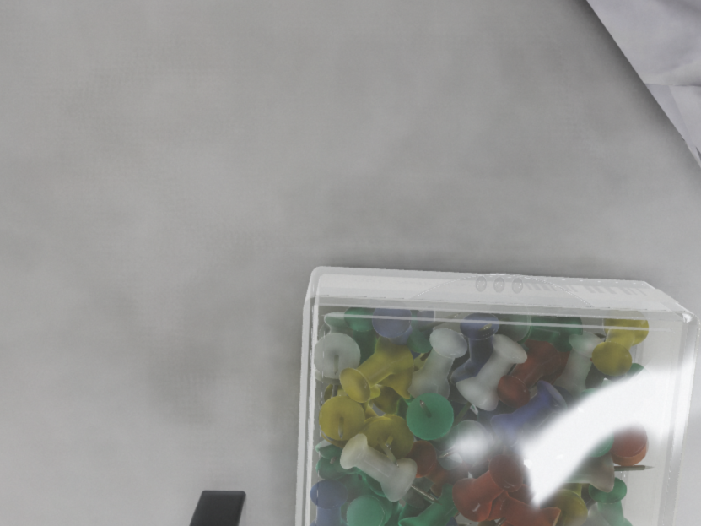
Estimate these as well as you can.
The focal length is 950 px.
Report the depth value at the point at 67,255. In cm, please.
18.6 centimetres or so.
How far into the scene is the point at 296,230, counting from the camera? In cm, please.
I'd say 18.5 centimetres.
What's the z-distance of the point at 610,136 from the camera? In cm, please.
18.2 centimetres.
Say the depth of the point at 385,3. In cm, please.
I'd say 17.7 centimetres.
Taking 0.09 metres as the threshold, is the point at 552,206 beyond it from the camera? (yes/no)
yes
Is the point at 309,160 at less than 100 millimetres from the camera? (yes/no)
no
